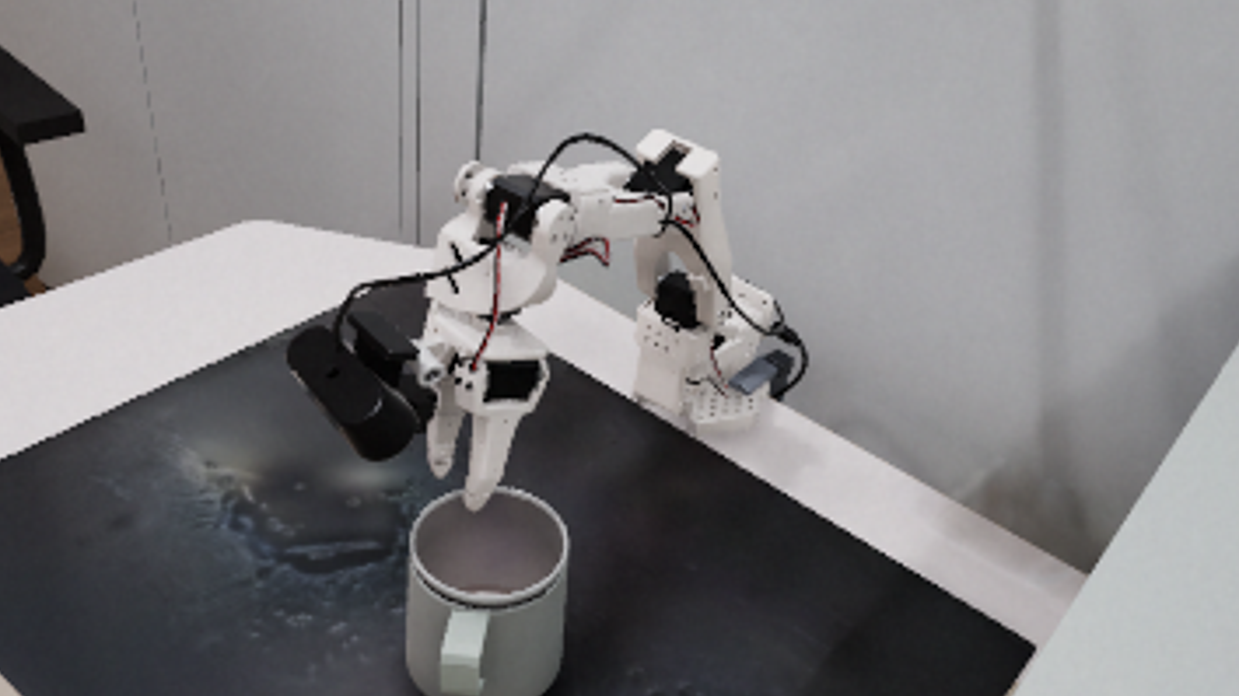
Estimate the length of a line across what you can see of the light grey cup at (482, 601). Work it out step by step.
Actual size ≈ 8.6 cm
Edge pixels: (406, 601), (563, 601)
Size in pixels = 563 − 406 = 157 px
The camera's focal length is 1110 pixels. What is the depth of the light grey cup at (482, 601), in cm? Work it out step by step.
Distance from the camera = focal length × actual size ÷ size in pixels = 1110 × 8.6 ÷ 157 = 60.8 cm
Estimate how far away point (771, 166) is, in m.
0.92
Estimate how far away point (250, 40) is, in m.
1.30
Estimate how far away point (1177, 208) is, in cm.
73.3
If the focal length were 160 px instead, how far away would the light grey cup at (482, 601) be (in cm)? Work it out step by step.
Distance from the camera = focal length × actual size ÷ size in pixels = 160 × 8.6 ÷ 157 = 8.8 cm
